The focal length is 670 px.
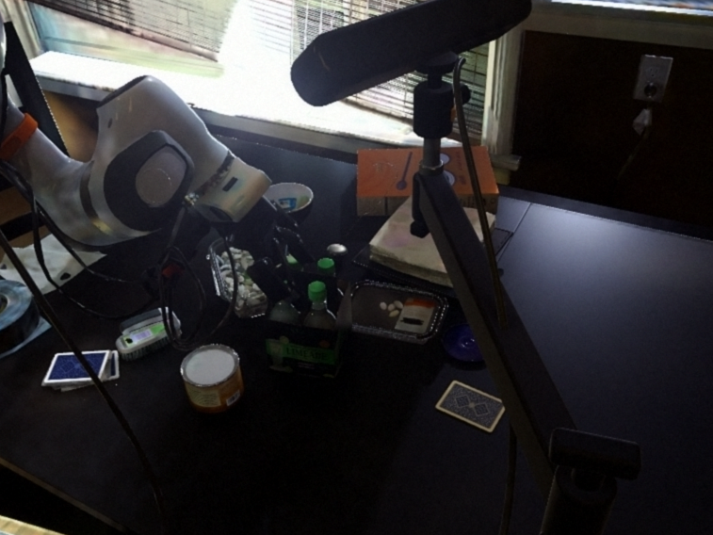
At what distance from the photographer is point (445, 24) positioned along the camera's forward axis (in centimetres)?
38.3

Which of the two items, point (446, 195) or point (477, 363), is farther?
point (477, 363)

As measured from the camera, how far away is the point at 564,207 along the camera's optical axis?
6.182ft

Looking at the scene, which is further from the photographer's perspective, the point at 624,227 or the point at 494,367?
the point at 624,227

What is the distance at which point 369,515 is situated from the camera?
2.773 feet

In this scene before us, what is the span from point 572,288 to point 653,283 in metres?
0.142

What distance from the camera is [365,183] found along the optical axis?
1.394 meters

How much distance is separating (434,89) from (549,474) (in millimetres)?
235

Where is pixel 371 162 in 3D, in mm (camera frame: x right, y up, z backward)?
(32, 230, -1455)

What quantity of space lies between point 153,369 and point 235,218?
1.421 ft

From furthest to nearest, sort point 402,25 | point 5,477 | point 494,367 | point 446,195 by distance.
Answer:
point 5,477 > point 446,195 > point 402,25 > point 494,367

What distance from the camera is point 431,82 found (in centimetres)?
39.7

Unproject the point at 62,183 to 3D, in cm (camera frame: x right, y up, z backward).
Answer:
(-32.5, 9.3, -72.6)

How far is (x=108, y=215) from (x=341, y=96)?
396 mm

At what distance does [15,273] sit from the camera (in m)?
1.264

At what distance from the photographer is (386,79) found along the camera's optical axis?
0.383 meters

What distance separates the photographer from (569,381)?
1.012m

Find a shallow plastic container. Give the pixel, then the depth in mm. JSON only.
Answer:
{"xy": [414, 320], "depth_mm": 1122}
